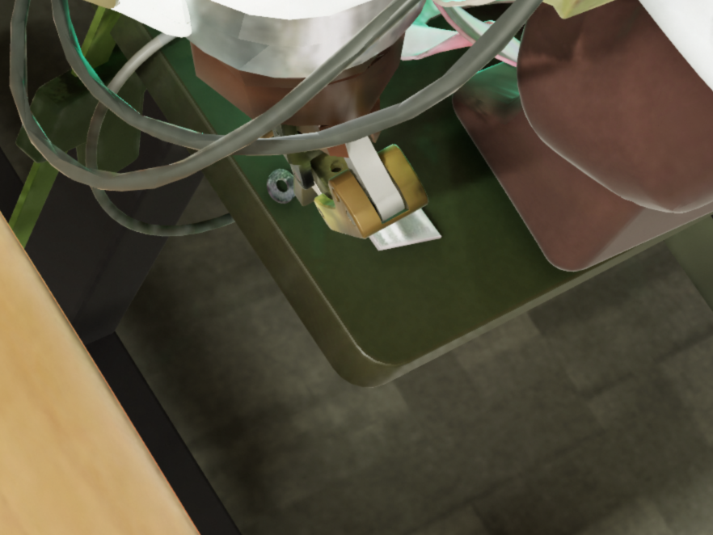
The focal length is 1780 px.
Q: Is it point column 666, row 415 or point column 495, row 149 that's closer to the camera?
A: Point column 495, row 149.
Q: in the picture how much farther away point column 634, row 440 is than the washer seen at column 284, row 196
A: 0.99 m.
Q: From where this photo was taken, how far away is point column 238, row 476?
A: 1.52 m.
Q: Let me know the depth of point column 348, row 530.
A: 1.54 m.
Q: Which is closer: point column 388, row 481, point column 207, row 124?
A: Point column 207, row 124.
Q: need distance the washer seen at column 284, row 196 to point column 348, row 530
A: 0.86 m.
